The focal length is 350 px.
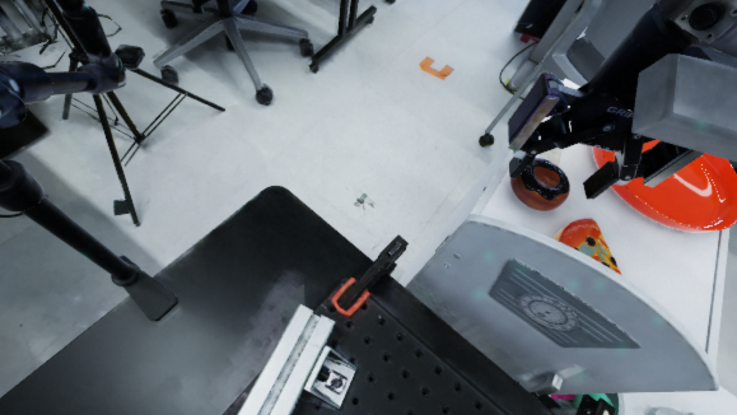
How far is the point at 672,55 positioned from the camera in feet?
0.542

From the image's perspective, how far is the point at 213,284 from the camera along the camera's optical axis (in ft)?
1.266

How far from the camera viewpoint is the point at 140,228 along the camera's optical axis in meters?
1.117

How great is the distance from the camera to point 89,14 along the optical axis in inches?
11.08

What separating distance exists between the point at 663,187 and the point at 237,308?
513 mm

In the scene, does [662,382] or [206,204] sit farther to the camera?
[206,204]

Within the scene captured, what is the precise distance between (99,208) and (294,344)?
1140 mm

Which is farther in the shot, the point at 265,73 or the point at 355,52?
the point at 355,52

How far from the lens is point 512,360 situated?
1.634 feet

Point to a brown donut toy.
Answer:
[553, 185]

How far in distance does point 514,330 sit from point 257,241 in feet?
1.098

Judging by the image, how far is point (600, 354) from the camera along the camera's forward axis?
0.361 metres

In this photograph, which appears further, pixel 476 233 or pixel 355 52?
pixel 355 52

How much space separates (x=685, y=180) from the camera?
42.3cm

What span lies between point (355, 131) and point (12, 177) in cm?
128.8

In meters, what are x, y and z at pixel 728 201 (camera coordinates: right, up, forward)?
(0.431, 0.007, 0.410)

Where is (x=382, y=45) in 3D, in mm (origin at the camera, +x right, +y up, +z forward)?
(73, 831, 1759)

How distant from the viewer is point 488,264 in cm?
36.9
